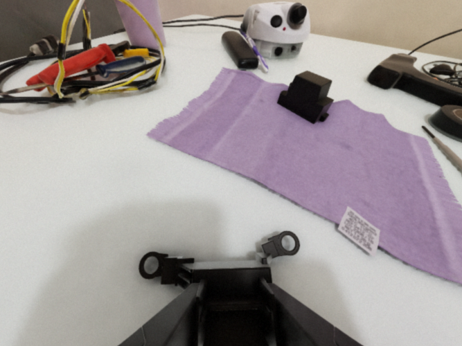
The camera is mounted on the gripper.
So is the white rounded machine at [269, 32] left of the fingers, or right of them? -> Compared with the jaws, the white rounded machine at [269, 32] is off to the right.
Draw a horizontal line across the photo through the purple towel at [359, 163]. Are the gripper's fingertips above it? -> No.
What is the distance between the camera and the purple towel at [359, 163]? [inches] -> In camera coordinates, the purple towel at [359, 163] has a depth of 7.1 in.
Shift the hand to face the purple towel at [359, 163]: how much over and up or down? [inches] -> In the plane perpendicular to the gripper's axis, the tool must move to align with the purple towel at [359, 163] by 5.8 in right and 3.0 in up.
